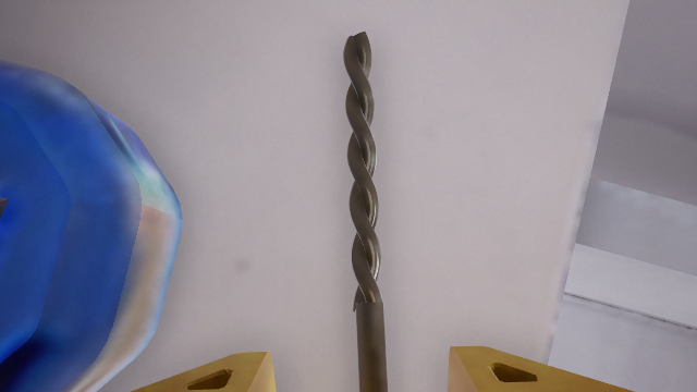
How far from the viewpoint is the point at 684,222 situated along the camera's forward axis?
0.146 metres

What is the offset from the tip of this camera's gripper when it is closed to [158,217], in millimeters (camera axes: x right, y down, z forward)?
(-33, -25, 2)

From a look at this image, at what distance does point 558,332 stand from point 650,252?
0.545ft

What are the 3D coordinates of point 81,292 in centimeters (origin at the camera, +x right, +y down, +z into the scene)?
(-3.8, 1.4, 8.3)

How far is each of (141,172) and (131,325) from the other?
24 millimetres

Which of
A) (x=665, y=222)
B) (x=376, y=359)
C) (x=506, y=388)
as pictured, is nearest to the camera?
(x=506, y=388)

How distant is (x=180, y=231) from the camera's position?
109 mm

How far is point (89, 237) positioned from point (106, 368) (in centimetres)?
2.5

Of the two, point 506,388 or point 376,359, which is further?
point 376,359

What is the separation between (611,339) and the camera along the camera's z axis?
0.976 ft

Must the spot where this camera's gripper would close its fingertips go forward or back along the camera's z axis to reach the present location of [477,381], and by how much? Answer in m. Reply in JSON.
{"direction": "back", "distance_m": 0.018}

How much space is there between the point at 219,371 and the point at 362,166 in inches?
1.69

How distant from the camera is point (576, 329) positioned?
298mm

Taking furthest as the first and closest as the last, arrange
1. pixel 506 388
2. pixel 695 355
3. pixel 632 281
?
pixel 695 355 → pixel 632 281 → pixel 506 388

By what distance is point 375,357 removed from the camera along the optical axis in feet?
0.332

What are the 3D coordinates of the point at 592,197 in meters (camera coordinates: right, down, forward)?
(0.061, 0.000, 0.147)

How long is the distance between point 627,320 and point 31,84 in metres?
0.294

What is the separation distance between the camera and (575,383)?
7.5 cm

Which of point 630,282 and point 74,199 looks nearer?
point 74,199

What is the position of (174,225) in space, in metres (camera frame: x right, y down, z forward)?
(-0.031, 0.005, 0.106)

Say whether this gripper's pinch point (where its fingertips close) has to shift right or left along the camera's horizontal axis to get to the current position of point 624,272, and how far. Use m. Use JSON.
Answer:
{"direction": "right", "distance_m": 0.079}

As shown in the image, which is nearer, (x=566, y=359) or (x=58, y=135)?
(x=58, y=135)

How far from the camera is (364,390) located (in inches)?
3.98

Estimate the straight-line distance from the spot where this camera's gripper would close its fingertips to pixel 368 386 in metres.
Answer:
0.007

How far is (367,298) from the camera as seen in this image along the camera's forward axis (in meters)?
0.103

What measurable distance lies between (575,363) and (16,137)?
28.2cm

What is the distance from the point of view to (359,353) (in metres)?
0.102
